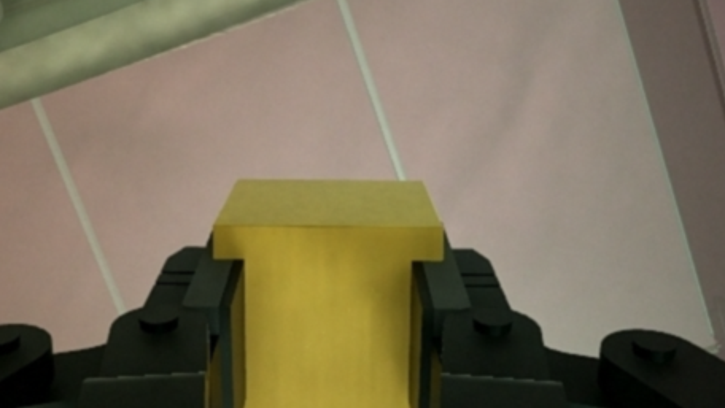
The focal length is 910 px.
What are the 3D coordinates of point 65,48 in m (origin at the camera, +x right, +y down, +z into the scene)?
(-0.042, -0.022, 0.127)

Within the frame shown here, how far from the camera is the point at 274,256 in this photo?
13.5cm

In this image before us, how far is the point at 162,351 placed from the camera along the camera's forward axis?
0.347 ft

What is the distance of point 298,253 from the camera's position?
13.5 centimetres

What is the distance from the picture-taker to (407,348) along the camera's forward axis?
13.9 centimetres

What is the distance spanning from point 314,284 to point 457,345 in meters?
0.033

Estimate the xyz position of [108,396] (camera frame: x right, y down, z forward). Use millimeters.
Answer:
(-24, 19, 87)

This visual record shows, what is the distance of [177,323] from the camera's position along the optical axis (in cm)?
11.1

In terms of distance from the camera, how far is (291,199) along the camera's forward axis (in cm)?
15.0

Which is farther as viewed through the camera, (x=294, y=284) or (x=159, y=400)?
(x=294, y=284)

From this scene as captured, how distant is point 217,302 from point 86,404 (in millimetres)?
36

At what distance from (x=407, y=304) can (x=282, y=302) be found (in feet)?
0.062

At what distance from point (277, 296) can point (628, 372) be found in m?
0.054

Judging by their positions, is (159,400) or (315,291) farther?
(315,291)

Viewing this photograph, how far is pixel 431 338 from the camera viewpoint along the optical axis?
0.122 m

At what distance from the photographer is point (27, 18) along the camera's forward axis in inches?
5.47
